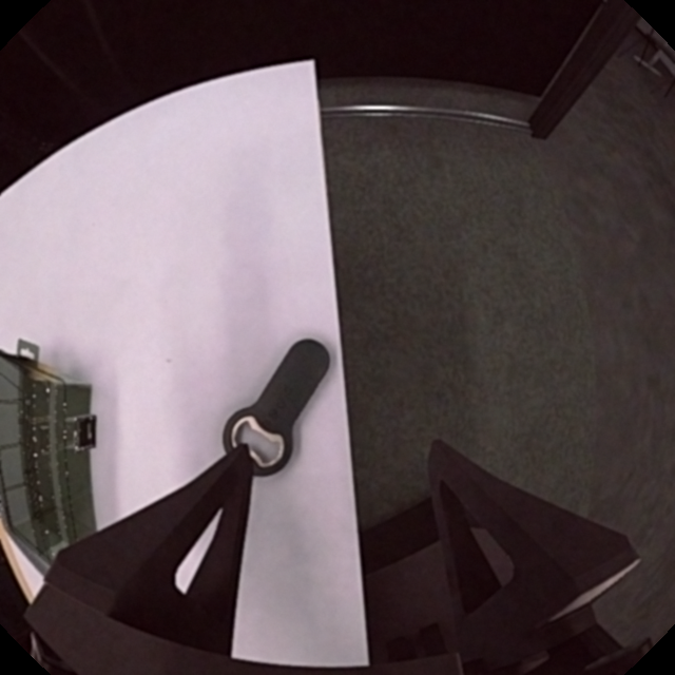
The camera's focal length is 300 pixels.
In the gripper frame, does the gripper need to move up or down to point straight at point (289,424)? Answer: down
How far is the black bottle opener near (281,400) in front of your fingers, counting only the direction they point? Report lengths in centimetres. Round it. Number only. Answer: 7
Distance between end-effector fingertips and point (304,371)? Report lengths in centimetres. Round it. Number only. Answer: 8
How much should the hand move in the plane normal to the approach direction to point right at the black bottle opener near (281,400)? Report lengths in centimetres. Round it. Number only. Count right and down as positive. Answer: -3, 2
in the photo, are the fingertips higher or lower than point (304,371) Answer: lower
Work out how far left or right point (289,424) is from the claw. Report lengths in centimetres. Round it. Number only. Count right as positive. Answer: -3
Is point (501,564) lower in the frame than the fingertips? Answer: yes
